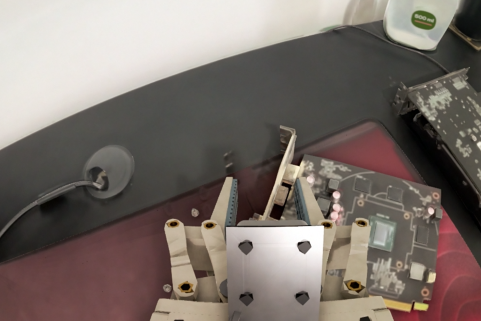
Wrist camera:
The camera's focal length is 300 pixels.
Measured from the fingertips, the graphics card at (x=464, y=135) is 8 inches away.
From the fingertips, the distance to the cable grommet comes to 6 inches.
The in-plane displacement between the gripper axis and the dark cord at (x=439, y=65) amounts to 10 inches to the right and 3 inches up.
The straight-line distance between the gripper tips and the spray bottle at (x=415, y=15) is 12 inches.
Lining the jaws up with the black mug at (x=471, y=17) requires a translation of 13 inches to the right and 6 inches up.
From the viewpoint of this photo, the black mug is 14 inches away.
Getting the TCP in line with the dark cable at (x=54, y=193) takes 8 inches to the left and 1 inch down.
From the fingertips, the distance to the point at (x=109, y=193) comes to 6 inches.
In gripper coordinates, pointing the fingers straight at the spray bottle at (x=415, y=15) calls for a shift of 8 inches to the right and 6 inches up.
